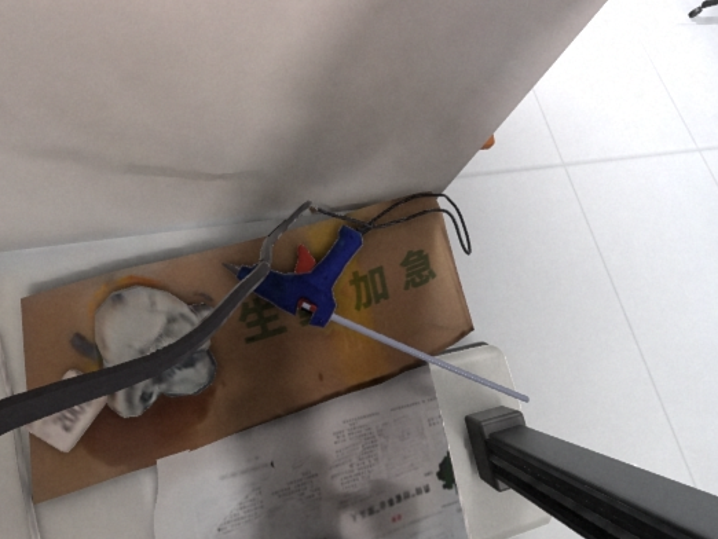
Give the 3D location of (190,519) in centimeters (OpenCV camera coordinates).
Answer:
(-15.6, 22.6, 30.1)

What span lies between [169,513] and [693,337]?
1.851 m

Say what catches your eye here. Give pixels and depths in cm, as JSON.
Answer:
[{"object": "long thin grey rod", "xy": [29, 508], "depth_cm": 28.1}, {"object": "glue stick", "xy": [460, 373], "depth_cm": 35.4}, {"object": "blue glue gun", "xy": [301, 281], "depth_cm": 32.4}]

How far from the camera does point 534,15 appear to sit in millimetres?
171

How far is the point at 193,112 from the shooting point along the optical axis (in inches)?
7.34

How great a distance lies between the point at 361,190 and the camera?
34.9cm

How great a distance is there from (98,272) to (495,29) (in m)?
0.417

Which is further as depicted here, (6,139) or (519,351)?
(519,351)

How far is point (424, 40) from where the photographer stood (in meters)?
0.172

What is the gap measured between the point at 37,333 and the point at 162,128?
25.3 centimetres

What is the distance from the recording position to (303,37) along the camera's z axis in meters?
0.154

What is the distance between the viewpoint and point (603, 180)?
1.464 m

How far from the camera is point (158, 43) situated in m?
0.140

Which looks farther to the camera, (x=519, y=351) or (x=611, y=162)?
(x=611, y=162)

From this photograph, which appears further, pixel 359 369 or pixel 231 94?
pixel 359 369

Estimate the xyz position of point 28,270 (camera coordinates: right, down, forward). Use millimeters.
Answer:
(-349, -1, 319)

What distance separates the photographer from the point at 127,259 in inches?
13.39
